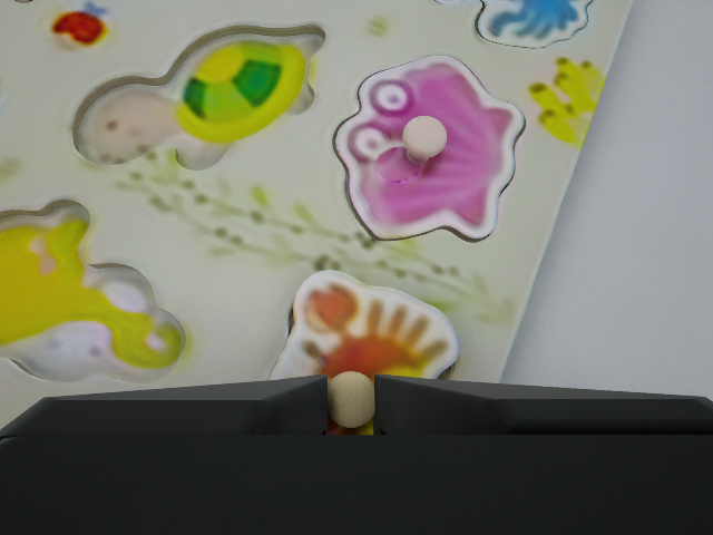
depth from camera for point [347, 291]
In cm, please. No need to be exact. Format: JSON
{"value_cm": 13}

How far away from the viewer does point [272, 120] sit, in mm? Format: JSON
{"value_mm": 148}

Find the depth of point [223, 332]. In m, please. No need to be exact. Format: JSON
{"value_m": 0.12}

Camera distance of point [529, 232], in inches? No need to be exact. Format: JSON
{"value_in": 5}

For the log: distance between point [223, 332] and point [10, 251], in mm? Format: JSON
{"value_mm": 63}

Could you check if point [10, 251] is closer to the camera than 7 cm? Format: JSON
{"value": false}

